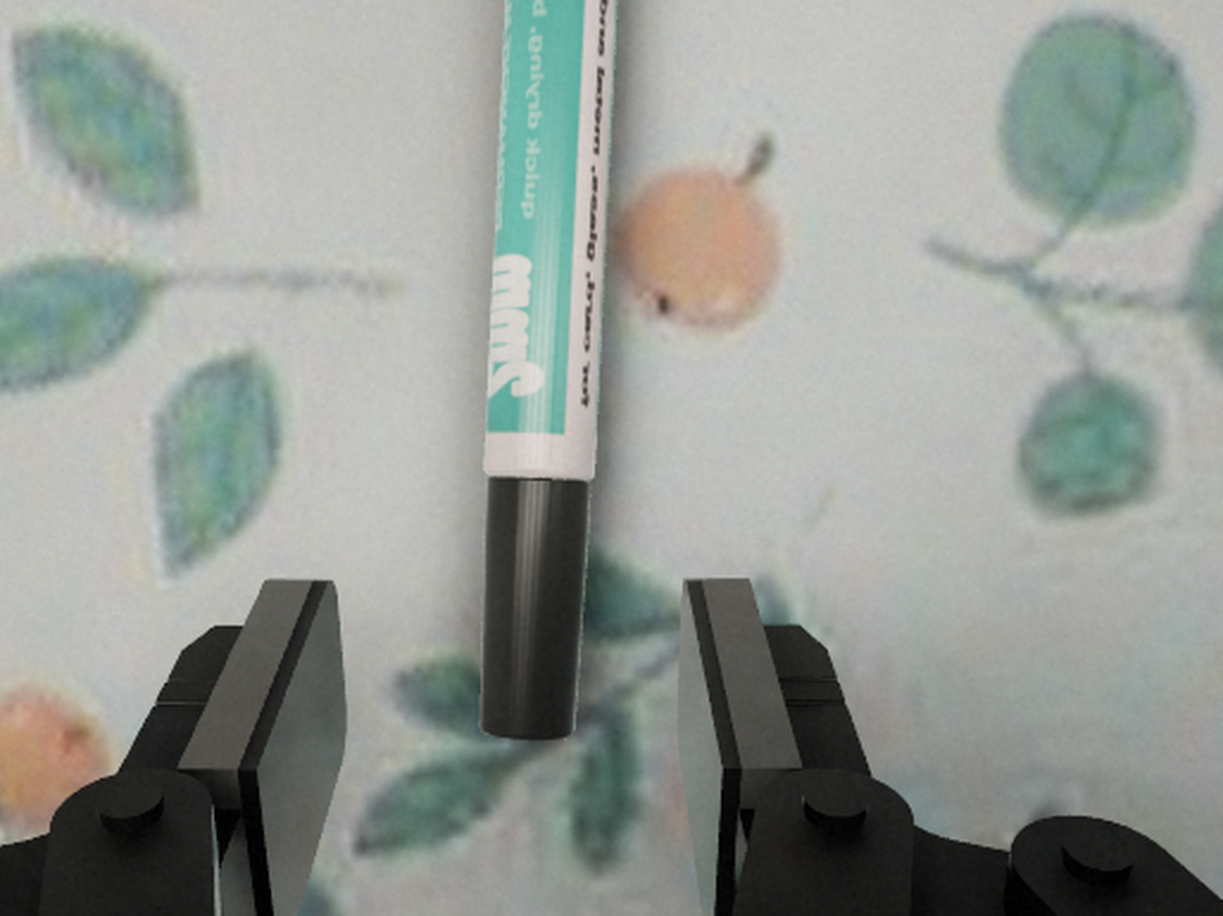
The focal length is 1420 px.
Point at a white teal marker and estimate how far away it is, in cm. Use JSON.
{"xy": [560, 434], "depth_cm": 20.0}
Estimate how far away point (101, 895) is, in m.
0.100
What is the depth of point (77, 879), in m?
0.102
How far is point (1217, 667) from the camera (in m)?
0.216
